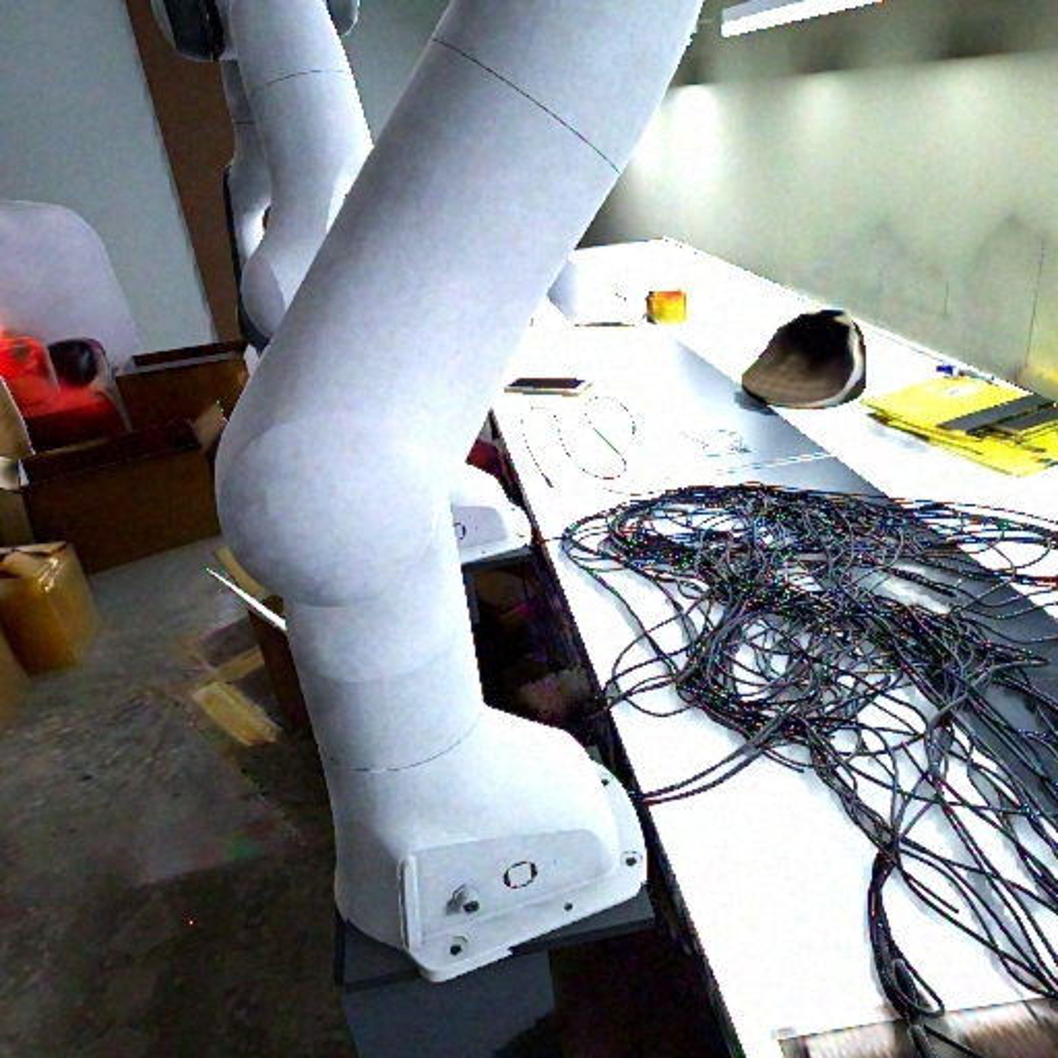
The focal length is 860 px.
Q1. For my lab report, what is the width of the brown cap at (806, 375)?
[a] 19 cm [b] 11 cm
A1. a

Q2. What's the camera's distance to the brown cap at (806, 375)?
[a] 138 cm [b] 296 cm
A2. a

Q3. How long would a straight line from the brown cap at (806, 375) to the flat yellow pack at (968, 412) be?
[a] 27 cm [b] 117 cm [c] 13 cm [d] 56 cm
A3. a

